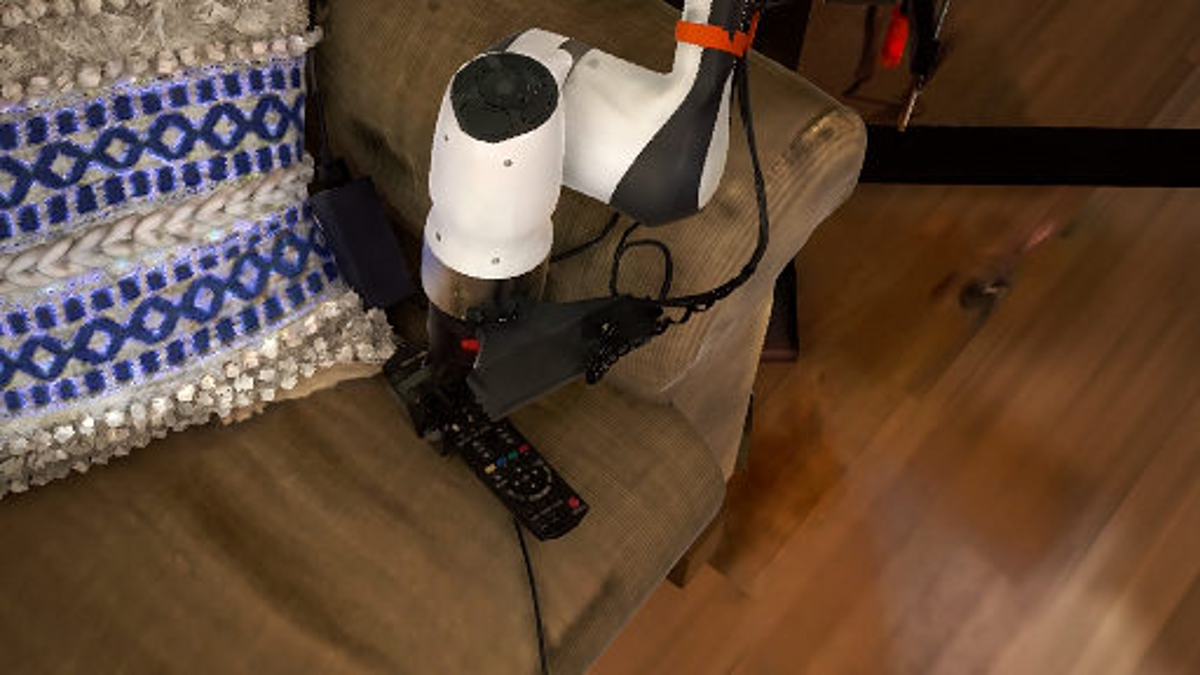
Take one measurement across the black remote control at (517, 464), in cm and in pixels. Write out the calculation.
Actual size ≈ 4.9 cm
Edge pixels: (490, 491), (534, 449)
Size in the image = √((534 - 490)² + (491 - 449)²) = 61 px
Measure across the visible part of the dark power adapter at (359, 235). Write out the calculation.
Actual size ≈ 14.5 cm
Edge pixels: (326, 152), (390, 313)
Size in the image = √((390 - 326)² + (313 - 152)²) = 173 px
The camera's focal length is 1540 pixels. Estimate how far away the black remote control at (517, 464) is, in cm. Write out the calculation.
Distance from the camera = focal length · actual size / size in the image = 1540 · 4.9 / 61 = 123.7 cm
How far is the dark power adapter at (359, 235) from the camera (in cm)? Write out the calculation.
Distance from the camera = focal length · actual size / size in the image = 1540 · 14.5 / 173 = 129.1 cm
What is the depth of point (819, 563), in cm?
175.1
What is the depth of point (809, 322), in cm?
193.0
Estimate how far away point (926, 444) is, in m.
1.844
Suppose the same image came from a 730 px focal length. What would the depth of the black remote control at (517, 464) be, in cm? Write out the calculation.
Distance from the camera = focal length · actual size / size in the image = 730 · 4.9 / 61 = 58.6 cm
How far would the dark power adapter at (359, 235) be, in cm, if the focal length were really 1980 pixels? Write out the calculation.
Distance from the camera = focal length · actual size / size in the image = 1980 · 14.5 / 173 = 166.0 cm
